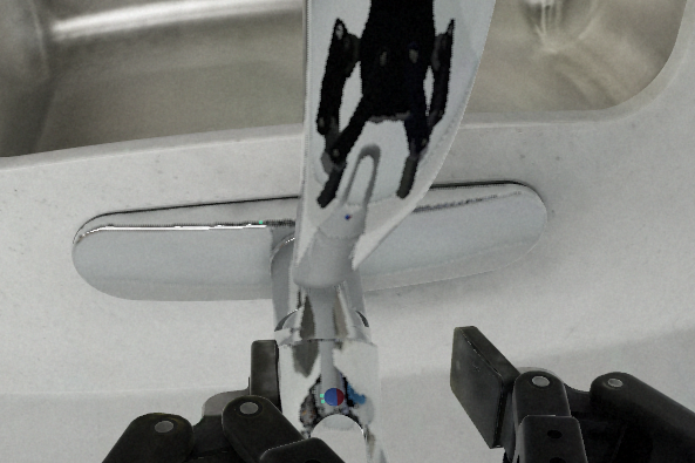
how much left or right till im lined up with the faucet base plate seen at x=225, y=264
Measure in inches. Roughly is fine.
Left by 2 in.

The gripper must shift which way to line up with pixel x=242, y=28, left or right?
Left.

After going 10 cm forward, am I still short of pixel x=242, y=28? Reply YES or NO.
YES.

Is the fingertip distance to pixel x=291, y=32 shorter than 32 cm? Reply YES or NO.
YES.

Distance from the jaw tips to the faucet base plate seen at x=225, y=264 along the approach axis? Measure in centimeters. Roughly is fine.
About 11 cm.

